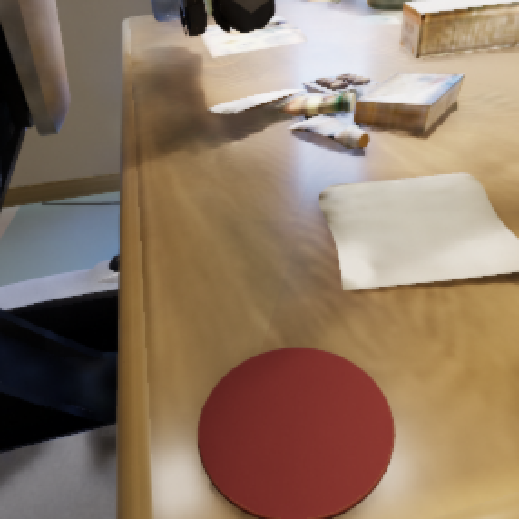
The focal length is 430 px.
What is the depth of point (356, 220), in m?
0.30
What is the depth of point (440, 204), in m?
0.30
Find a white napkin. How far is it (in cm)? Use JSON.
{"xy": [360, 220], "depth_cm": 30.4}
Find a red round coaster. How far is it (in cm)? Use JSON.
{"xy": [318, 440], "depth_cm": 18.7}
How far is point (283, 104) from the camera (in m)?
0.47
